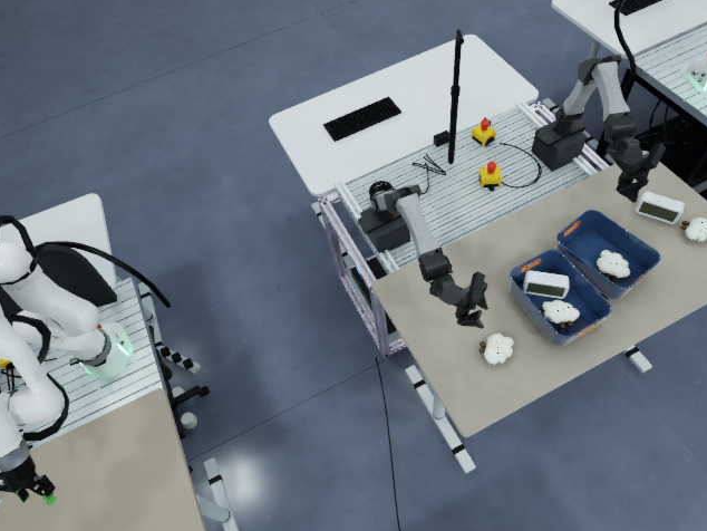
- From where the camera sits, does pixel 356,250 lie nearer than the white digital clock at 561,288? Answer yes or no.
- No
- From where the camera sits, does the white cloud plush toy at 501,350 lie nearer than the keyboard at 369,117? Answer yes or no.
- Yes
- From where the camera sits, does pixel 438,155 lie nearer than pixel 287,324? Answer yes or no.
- Yes
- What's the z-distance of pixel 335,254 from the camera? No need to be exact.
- From the viewpoint of this photo, pixel 335,254 is 2.6 meters away.
